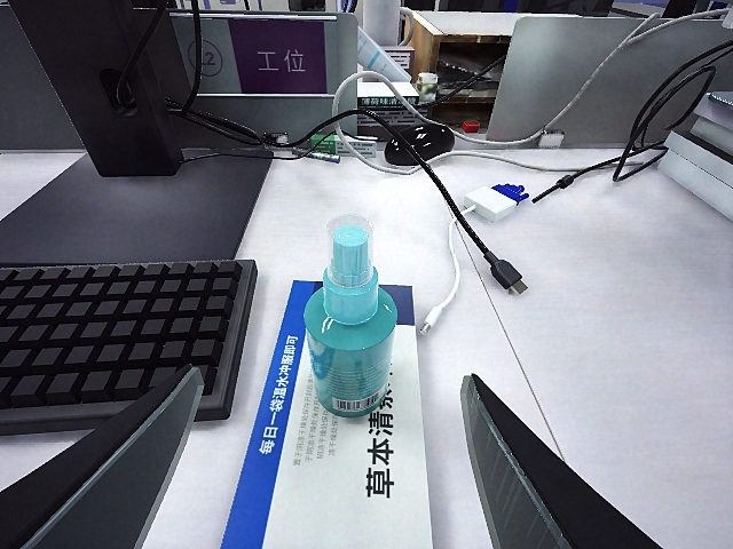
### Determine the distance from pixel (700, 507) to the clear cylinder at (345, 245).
Estimated: 249 millimeters.

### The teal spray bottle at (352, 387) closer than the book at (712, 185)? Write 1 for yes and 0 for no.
1

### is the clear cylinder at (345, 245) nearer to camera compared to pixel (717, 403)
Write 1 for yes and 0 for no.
1

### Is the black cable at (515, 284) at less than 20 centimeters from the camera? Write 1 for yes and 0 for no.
0

